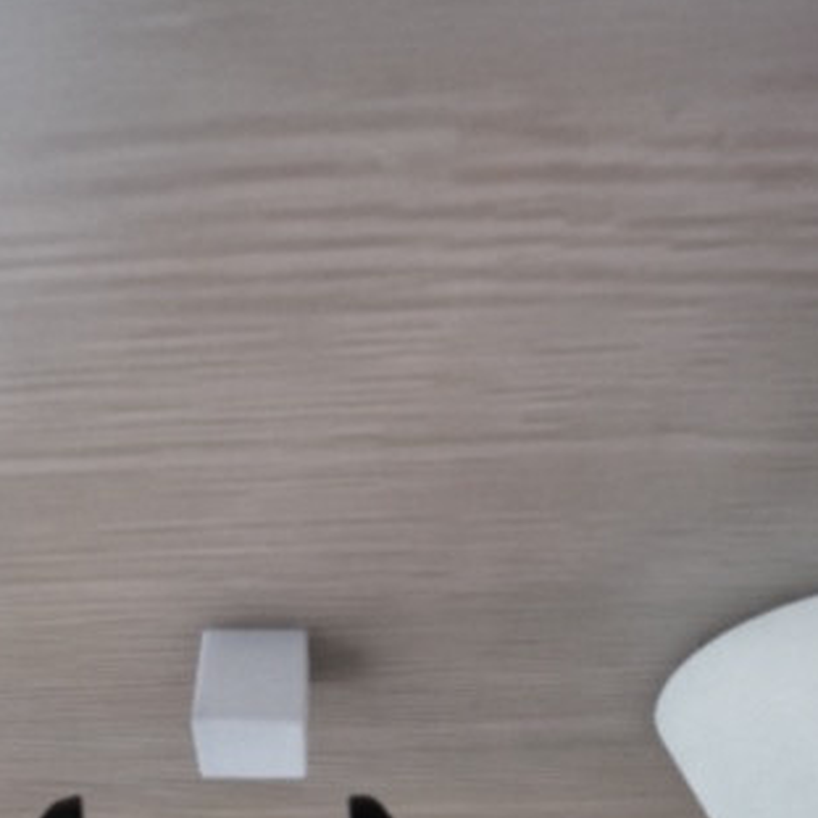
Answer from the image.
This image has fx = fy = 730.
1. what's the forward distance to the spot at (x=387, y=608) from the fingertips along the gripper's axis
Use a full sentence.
Depth-wise, along the approach, the spot at (x=387, y=608) lies in front of the fingers by 2.3 cm.
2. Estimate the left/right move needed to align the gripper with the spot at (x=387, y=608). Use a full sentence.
Taken left-right from the claw, the spot at (x=387, y=608) is located 2.5 cm right.
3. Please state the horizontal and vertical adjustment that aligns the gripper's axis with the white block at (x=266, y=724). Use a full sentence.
Depth aside, aligning with the white block at (x=266, y=724) needs a move of 0.2 cm right and 0.8 cm up.
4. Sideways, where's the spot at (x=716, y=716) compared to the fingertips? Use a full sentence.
The left/right displacement of the spot at (x=716, y=716) relative to the tool tip is 8.6 cm right.
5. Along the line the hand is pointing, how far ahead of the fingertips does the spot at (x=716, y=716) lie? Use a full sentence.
The along-axis distance from the fingertips to the spot at (x=716, y=716) works out to 1.6 cm.
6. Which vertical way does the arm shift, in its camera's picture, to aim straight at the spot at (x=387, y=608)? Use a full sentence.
From the wrist cam's viewpoint, getting the tool on the spot at (x=387, y=608) means going up.
